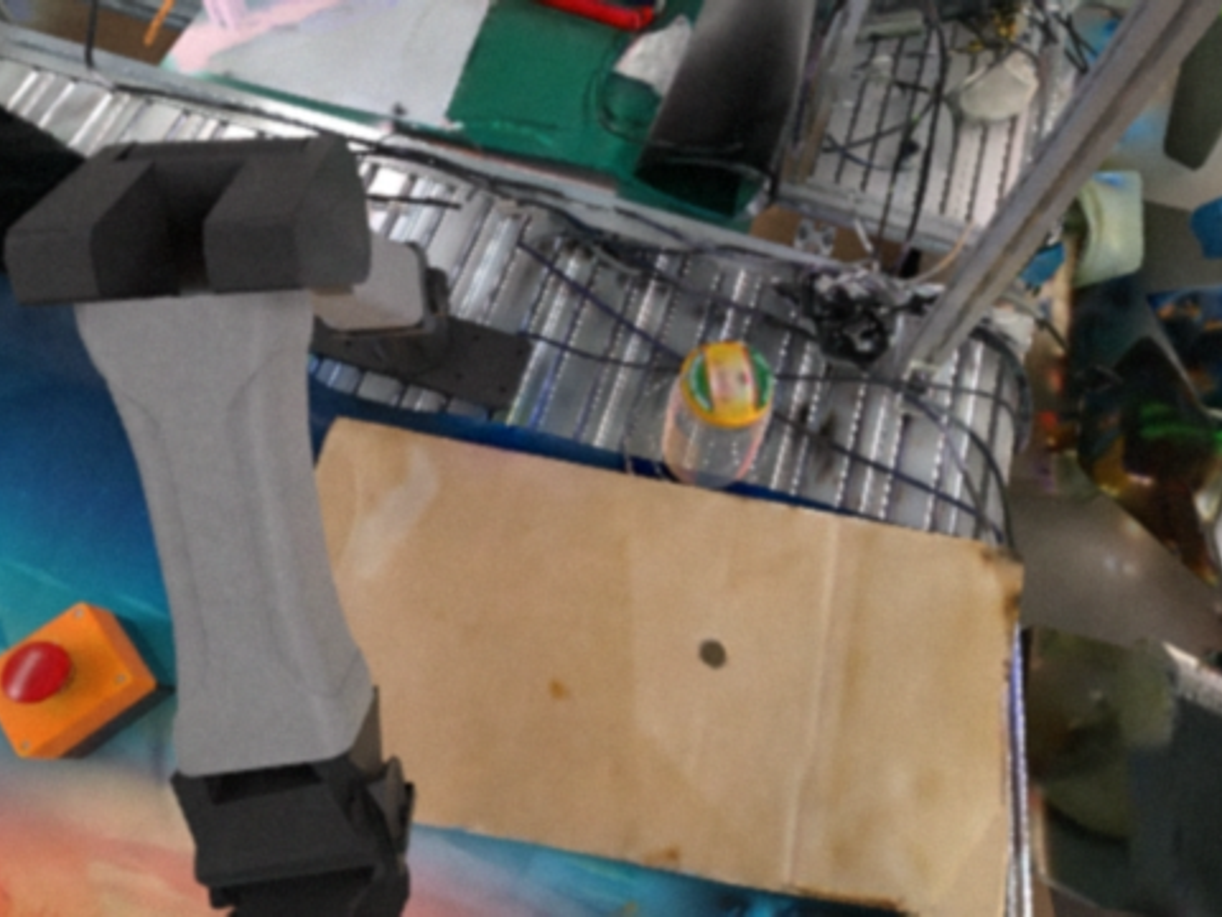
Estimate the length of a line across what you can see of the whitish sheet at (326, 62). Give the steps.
Real size ≈ 27.2 cm
Edge pixels: (208, 62), (465, 62)
Size in pixels = 465 - 208 = 257 px
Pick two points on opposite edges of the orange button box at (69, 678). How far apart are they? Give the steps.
Real size ≈ 9.1 cm
Edge pixels: (38, 631), (109, 738)
Size in pixels = √((109 - 38)² + (738 - 631)²) = 128 px
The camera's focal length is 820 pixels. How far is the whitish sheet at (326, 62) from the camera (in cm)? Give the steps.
Distance from the camera = focal length · real size / size in pixels = 820 · 27.2 / 257 = 86.8 cm
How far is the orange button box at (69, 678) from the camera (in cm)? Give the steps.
Distance from the camera = focal length · real size / size in pixels = 820 · 9.1 / 128 = 58.3 cm
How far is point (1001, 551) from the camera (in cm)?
68.0
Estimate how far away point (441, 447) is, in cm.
69.4
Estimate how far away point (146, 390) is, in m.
0.281
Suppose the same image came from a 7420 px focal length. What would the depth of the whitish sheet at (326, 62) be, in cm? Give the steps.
Distance from the camera = focal length · real size / size in pixels = 7420 · 27.2 / 257 = 785.3 cm
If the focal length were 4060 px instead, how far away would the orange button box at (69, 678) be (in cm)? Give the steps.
Distance from the camera = focal length · real size / size in pixels = 4060 · 9.1 / 128 = 288.6 cm
